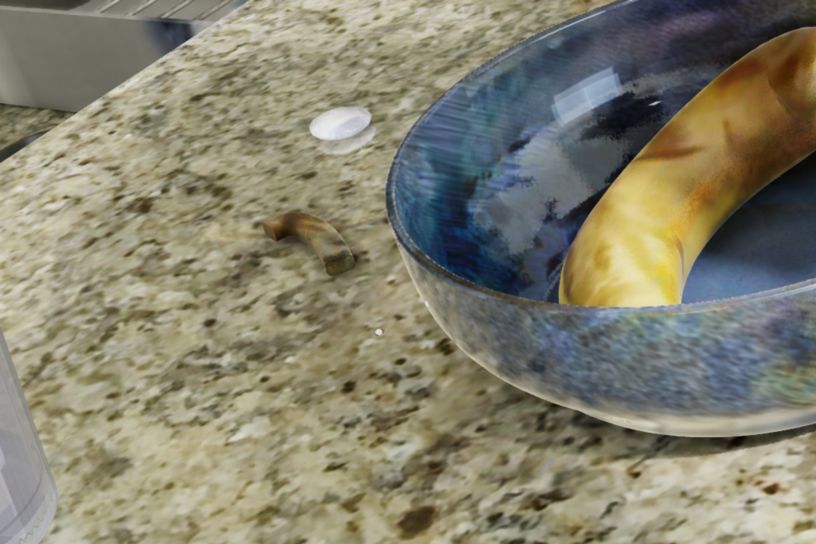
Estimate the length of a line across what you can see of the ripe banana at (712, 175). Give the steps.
Real span ≈ 3.4 cm
Endpoints: (661, 129), (744, 203)
Apparent span = √((744 − 661)² + (203 − 129)²) = 111 px
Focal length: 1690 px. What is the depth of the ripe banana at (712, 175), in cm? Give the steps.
Depth = focal length × real span ÷ apparent span = 1690 × 3.4 ÷ 111 = 51.8 cm
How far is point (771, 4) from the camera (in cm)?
52.7
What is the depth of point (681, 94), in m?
0.54
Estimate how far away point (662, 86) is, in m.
0.54
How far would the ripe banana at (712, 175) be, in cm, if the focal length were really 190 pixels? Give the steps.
Depth = focal length × real span ÷ apparent span = 190 × 3.4 ÷ 111 = 5.8 cm
